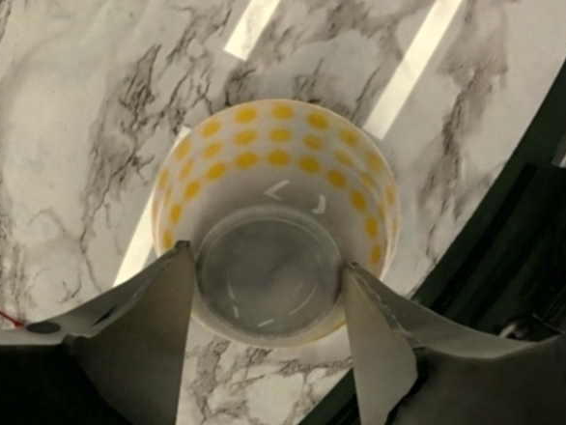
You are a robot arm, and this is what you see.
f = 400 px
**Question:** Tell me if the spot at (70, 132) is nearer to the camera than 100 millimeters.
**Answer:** No

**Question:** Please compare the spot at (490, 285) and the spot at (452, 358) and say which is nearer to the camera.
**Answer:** spot at (452, 358)

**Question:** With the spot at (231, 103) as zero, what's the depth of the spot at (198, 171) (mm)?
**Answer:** -59

